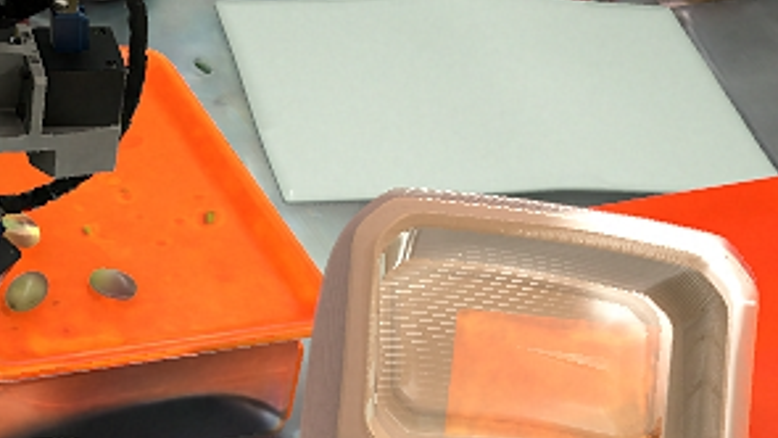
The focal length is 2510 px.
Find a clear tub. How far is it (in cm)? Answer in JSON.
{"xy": [716, 407], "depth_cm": 124.3}
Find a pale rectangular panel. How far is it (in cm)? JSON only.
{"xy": [410, 85], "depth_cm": 187.3}
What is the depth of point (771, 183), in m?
1.640
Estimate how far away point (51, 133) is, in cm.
88.0
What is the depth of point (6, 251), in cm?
127.0
